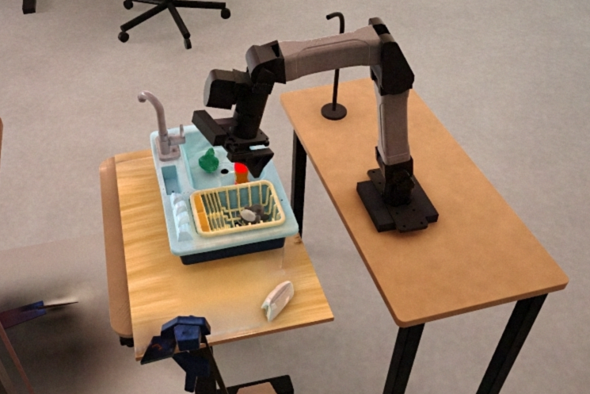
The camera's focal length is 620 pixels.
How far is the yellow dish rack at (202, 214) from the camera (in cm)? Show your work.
Real span ≈ 18.5 cm
Edges: (193, 215), (278, 201)
Span in pixels = √((278 - 193)² + (215 - 201)²) = 86 px
Depth = focal length × real span / span in pixels = 620 × 18.5 / 86 = 133.4 cm
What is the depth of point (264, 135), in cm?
127.5
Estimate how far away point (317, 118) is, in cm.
173.1
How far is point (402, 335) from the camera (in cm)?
134.4
